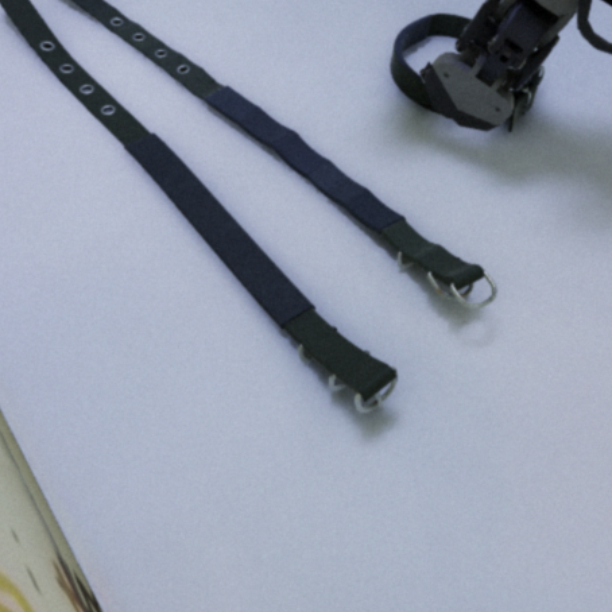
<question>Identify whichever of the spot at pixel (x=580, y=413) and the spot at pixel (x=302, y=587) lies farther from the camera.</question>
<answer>The spot at pixel (x=580, y=413)</answer>
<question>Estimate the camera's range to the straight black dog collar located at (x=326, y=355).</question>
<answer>302 mm</answer>
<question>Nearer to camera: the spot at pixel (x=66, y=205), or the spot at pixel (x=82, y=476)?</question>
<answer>The spot at pixel (x=82, y=476)</answer>
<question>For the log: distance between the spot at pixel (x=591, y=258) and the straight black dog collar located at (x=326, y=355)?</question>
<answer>189 mm</answer>
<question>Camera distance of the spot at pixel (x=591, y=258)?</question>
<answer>365 mm</answer>
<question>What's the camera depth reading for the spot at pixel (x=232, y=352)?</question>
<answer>323 mm</answer>
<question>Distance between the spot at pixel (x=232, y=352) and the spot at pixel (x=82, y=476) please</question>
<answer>85 mm</answer>
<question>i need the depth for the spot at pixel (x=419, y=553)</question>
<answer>271 mm</answer>
